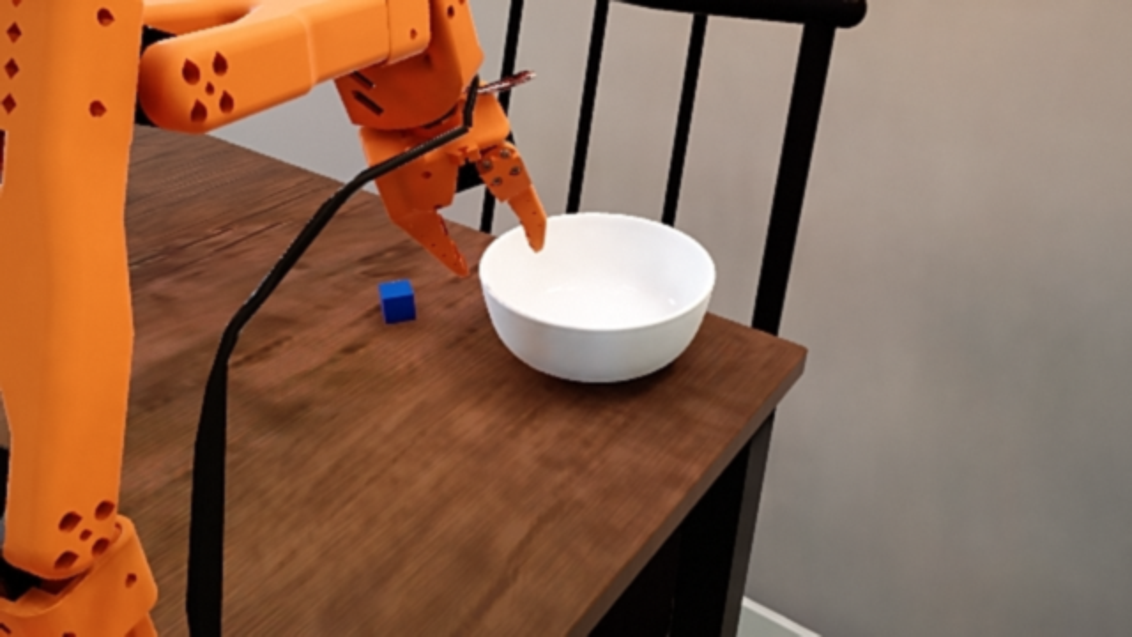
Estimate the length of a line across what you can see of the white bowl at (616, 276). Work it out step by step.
Physical size: about 12.2 cm
Edge pixels: (484, 298), (709, 298)
Size in pixels = 709 - 484 = 225 px
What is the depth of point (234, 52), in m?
0.226
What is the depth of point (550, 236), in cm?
54.7
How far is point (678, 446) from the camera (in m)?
0.444
